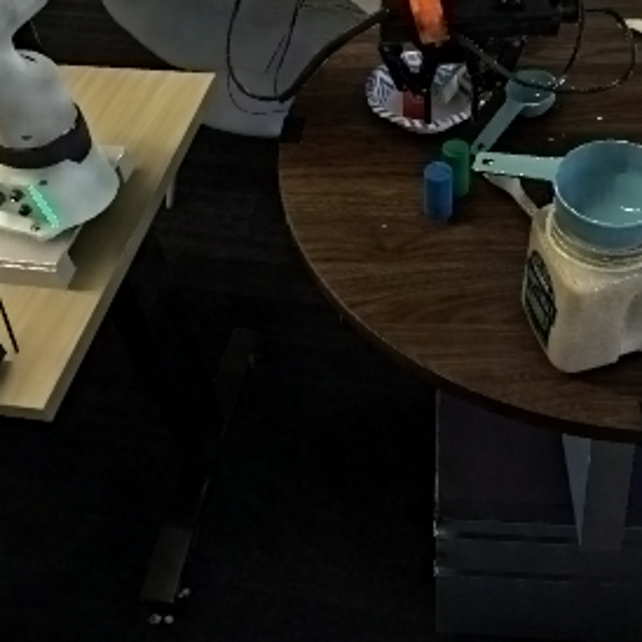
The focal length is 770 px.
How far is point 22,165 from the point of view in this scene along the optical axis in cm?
105.4

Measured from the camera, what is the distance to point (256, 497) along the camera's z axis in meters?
1.831

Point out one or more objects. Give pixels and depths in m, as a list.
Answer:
- teal container [596, 181]: 0.615 m

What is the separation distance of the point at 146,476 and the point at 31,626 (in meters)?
0.347

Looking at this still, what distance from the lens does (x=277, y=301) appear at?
214.8cm

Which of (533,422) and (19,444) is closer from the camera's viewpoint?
(533,422)

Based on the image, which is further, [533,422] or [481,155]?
[533,422]

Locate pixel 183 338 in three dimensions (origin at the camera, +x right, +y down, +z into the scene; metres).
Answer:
(-0.250, 0.022, 1.491)

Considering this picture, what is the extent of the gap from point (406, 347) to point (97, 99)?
0.951 m

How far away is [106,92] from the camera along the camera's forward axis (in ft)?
4.665

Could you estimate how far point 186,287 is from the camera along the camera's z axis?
2216mm

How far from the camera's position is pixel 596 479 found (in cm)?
95.5

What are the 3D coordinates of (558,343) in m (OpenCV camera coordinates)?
(0.205, 0.017, 0.657)

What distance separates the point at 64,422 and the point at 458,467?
3.955 ft

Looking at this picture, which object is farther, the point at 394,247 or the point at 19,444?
the point at 19,444

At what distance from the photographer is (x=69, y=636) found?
1.718 metres

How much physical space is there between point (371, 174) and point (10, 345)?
0.561 m

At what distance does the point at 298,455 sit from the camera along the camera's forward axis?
1.876m
